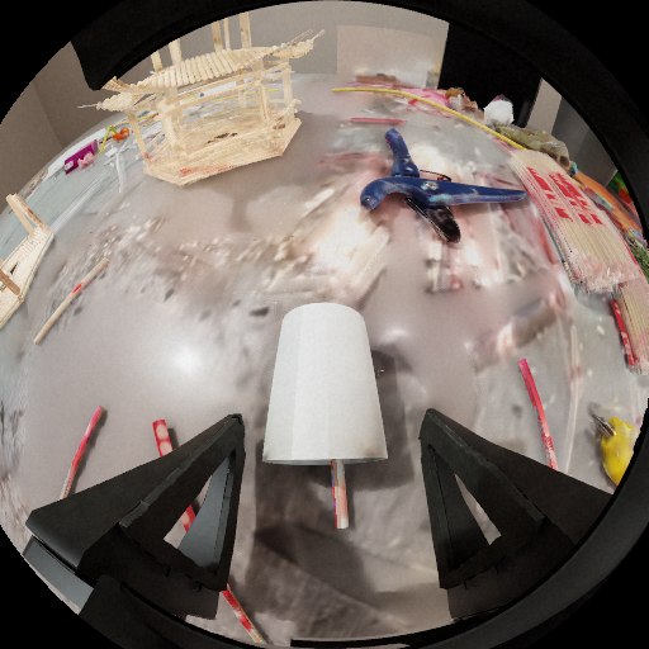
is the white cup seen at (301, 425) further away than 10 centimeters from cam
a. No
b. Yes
a
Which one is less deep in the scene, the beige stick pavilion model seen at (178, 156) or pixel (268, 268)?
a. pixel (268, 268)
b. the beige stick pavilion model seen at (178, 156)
a
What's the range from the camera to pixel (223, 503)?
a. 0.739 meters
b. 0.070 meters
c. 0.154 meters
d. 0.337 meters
b
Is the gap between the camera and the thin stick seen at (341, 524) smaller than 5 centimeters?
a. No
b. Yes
a
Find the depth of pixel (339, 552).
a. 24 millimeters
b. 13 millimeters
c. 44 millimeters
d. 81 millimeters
d
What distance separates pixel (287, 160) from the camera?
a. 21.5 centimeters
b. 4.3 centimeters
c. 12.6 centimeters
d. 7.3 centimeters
a
